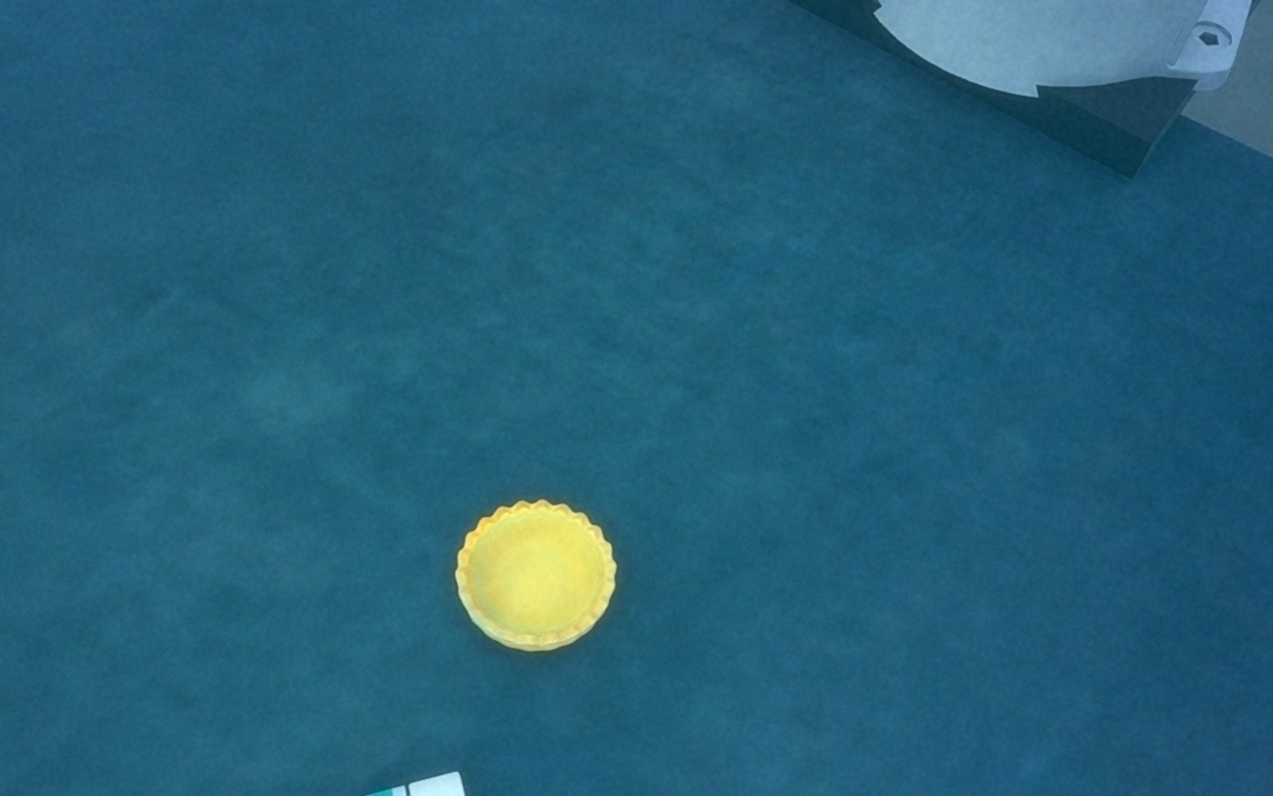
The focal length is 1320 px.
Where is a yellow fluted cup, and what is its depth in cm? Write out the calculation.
Position in the image: (523, 595)
Endpoints: (479, 522), (592, 626)
Apparent span = √((592 - 479)² + (626 - 522)²) = 154 px
Physical span ≈ 4.7 cm
Depth = focal length × physical span / apparent span = 1320 × 4.7 / 154 = 40.3 cm
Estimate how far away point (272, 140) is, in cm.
50.4
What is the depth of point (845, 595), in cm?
41.4
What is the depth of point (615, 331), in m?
0.465
